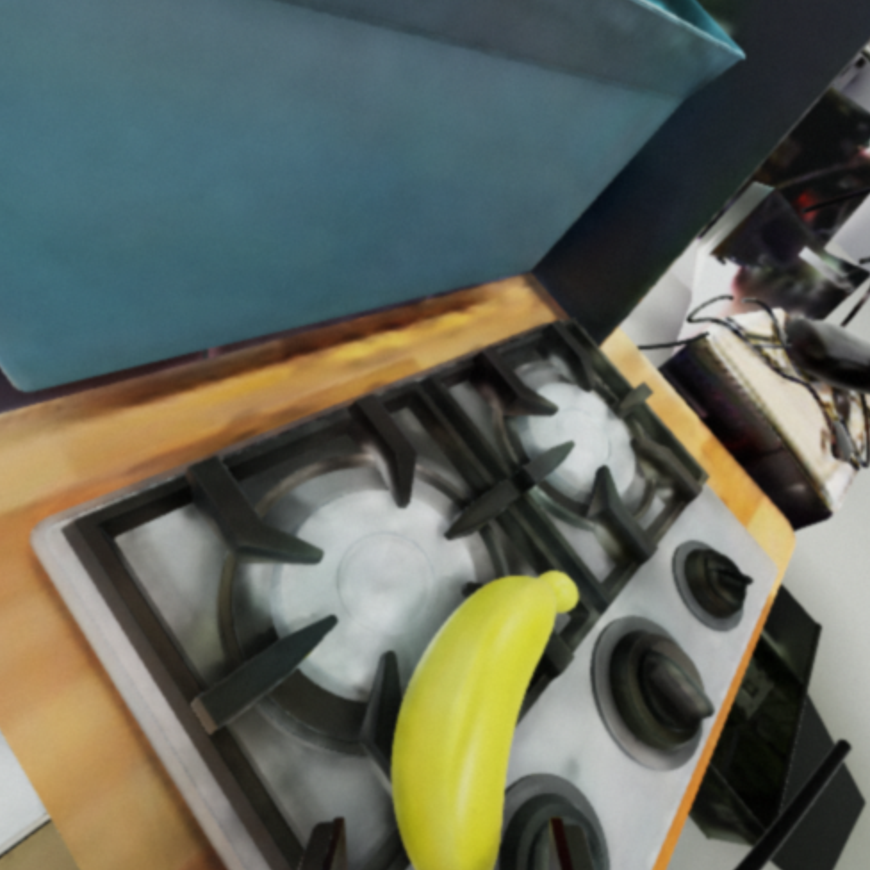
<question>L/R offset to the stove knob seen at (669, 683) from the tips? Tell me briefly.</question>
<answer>Best guess: 8.6 centimetres right.</answer>
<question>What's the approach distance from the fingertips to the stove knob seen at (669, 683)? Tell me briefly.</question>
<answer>7.4 centimetres along the approach axis.</answer>
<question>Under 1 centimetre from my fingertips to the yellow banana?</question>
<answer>no</answer>
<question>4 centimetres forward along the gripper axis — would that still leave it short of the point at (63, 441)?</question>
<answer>yes</answer>
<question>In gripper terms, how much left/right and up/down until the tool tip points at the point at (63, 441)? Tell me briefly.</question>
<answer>The move is 13.6 centimetres left and 9.3 centimetres up.</answer>
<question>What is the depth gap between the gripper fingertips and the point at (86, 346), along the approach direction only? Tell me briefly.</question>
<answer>Approx. 2.6 centimetres.</answer>
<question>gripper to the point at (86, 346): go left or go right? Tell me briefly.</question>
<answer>Looks like left.</answer>
